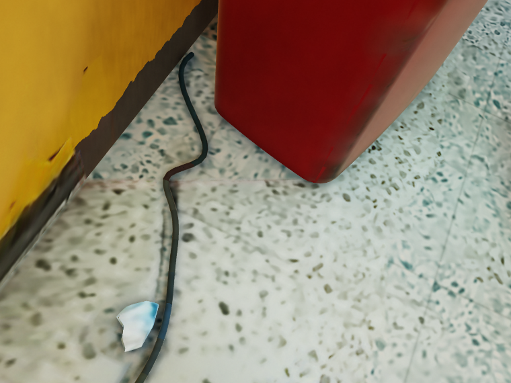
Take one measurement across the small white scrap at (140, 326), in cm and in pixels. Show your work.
Physical size ≈ 4.0 cm
Edge pixels: (135, 303), (144, 341)
Apparent size = √((144 − 135)² + (341 − 303)²) = 39 px
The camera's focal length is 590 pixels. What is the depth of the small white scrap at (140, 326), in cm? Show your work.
Distance = focal length × physical size / apparent size = 590 × 4.0 / 39 = 60.5 cm
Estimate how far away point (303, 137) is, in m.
0.699
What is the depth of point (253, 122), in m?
0.738
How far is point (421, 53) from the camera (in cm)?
59.8
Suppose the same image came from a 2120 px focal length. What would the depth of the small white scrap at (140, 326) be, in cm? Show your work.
Distance = focal length × physical size / apparent size = 2120 × 4.0 / 39 = 217.4 cm
